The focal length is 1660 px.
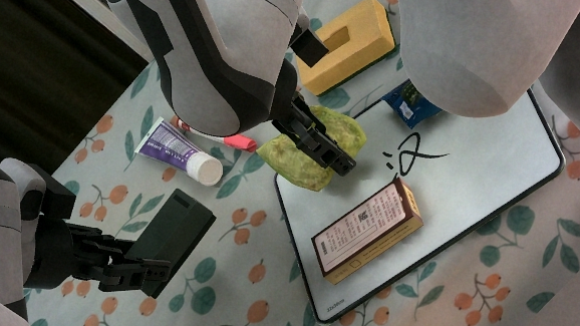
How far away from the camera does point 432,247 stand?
164.8cm

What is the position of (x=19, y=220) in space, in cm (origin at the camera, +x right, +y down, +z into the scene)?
(-24.9, 5.3, 152.6)

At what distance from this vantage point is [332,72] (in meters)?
1.84

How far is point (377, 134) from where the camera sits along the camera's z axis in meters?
1.77

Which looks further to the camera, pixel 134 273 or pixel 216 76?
pixel 134 273

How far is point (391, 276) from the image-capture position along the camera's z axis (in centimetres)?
166.1

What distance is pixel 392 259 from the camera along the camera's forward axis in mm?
1672

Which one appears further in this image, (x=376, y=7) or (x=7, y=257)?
(x=376, y=7)

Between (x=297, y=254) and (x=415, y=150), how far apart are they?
16.7 cm

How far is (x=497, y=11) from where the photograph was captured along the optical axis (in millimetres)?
1196

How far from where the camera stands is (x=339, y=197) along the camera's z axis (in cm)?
176.2

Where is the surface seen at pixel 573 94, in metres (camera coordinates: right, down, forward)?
(0.226, -0.054, 1.323)

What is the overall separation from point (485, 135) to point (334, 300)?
0.23 meters

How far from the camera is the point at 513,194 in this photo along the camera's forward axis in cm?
162.0

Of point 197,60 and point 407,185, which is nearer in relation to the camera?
point 197,60

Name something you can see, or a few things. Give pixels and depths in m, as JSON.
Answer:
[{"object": "yellow sponge", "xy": [346, 46], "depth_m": 1.835}, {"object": "grey eraser", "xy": [174, 236], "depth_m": 1.735}]

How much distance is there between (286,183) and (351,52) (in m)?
0.16

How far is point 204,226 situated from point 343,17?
0.30m
